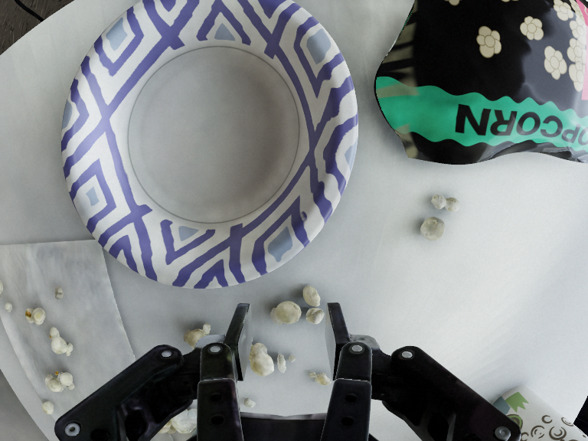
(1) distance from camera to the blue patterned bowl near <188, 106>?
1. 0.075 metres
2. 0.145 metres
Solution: 2
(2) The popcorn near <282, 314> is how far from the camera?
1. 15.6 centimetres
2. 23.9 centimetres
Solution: 1
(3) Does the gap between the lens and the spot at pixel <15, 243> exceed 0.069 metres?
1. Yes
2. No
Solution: 1
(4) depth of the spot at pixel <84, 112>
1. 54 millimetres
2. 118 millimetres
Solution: 2
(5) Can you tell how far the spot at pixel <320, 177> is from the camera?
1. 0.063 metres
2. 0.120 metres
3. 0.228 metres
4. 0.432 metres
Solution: 2
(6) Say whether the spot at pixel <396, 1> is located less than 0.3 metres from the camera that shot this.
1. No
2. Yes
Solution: 2
